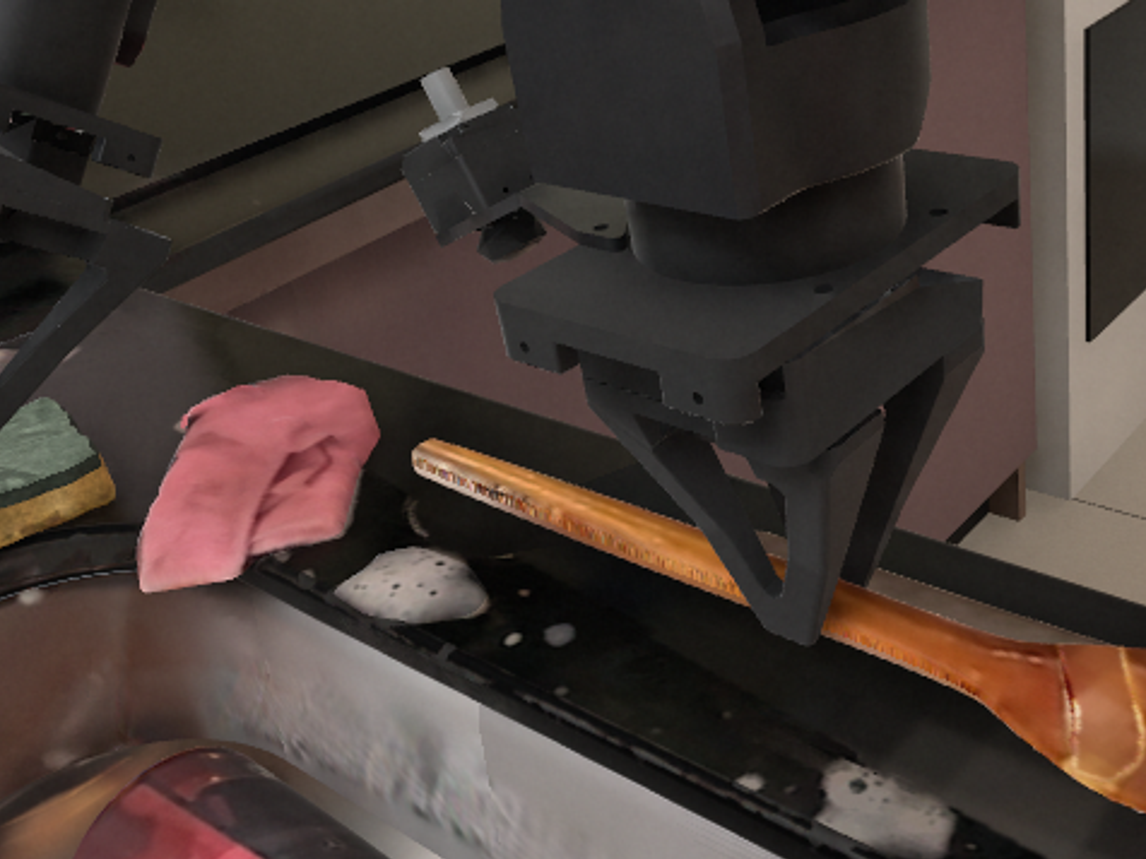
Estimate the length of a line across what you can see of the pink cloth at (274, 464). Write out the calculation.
True size ≈ 9.2 cm
Endpoints: (147, 519), (375, 422)
Apparent size = √((375 - 147)² + (519 - 422)²) = 248 px
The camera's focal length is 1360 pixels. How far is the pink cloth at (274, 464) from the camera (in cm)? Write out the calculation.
Distance from the camera = focal length × true size / apparent size = 1360 × 9.2 / 248 = 50.5 cm
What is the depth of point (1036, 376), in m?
1.921
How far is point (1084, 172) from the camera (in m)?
1.775
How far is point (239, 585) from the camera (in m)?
0.501
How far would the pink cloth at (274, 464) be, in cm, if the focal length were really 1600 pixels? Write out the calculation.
Distance from the camera = focal length × true size / apparent size = 1600 × 9.2 / 248 = 59.4 cm
